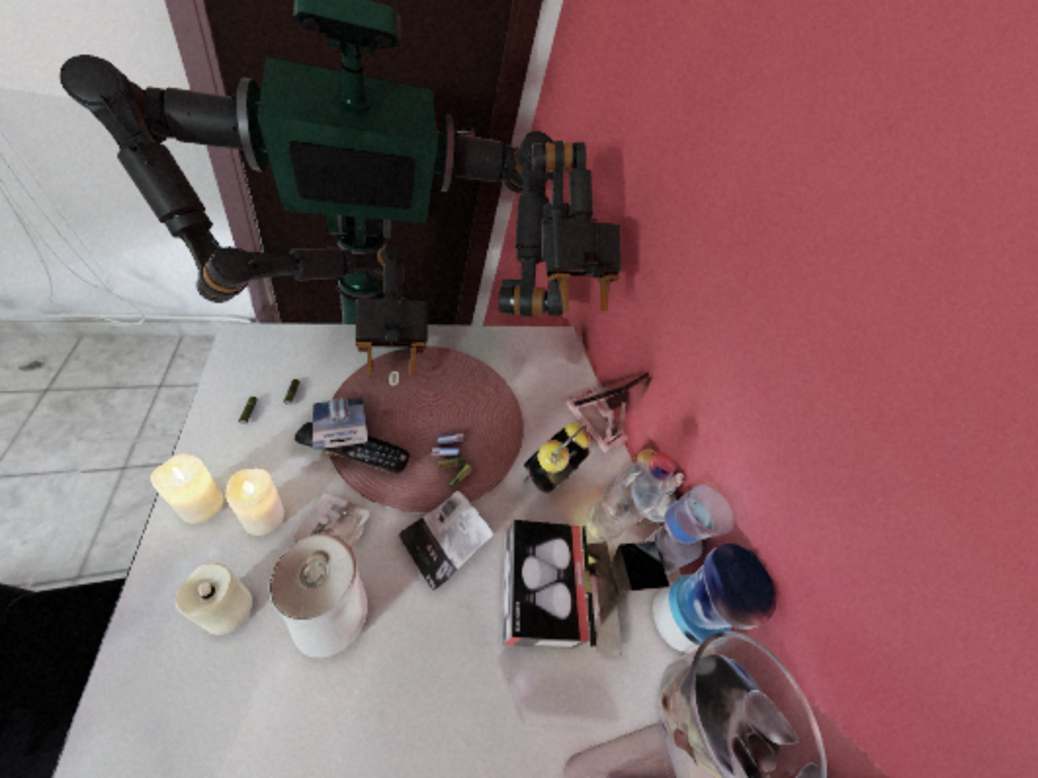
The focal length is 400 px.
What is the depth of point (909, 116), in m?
0.409
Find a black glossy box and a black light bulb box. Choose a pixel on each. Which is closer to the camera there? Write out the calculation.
Black glossy box: pixel (644, 556), depth ≈ 63.7 cm
Black light bulb box: pixel (532, 593), depth ≈ 56.6 cm
Compare the depths: 56.6 < 63.7
Closer to the camera: black light bulb box
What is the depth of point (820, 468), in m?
0.492
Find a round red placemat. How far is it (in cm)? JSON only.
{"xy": [468, 388], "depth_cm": 86.2}
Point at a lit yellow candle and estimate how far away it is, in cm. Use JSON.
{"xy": [262, 495], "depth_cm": 52.7}
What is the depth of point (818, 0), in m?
0.495
